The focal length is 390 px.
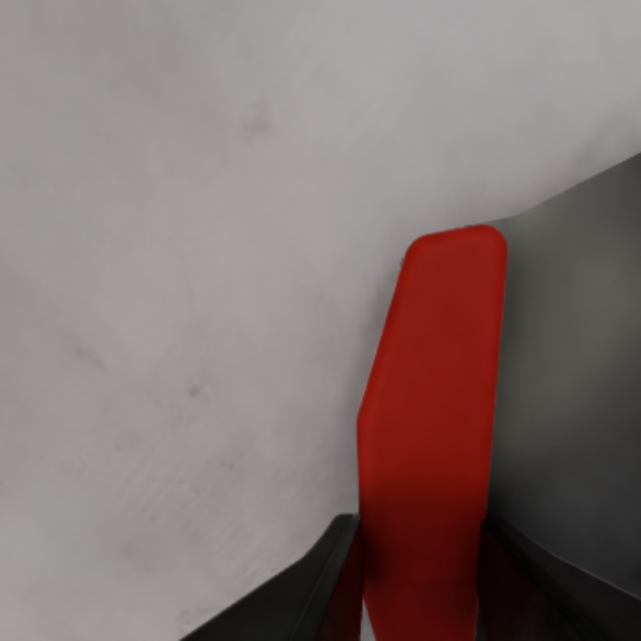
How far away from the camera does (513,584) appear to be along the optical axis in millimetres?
52

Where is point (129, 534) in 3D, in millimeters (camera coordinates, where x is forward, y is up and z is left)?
(128, -73, 62)

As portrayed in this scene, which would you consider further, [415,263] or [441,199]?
[441,199]

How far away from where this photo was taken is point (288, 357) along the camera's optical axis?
0.115 meters

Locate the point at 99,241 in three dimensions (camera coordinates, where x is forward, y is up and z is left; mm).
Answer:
(125, 17, 56)

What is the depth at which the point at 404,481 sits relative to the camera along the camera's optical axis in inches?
2.93

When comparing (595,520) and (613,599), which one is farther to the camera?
(595,520)

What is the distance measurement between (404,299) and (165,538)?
0.114 meters

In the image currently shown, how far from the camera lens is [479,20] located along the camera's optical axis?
10.4 cm

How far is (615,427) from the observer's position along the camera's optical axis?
7.3 cm

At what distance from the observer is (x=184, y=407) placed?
12.2 centimetres

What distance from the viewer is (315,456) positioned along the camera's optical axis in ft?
0.376

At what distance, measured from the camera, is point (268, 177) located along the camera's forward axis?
11.5cm

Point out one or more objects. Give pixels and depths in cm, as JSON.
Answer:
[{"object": "key holder", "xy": [609, 356], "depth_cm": 7.3}]

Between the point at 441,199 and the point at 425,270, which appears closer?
the point at 425,270

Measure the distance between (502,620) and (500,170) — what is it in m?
0.103

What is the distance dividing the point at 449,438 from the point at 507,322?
2.7cm

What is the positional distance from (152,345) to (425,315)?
0.084 meters
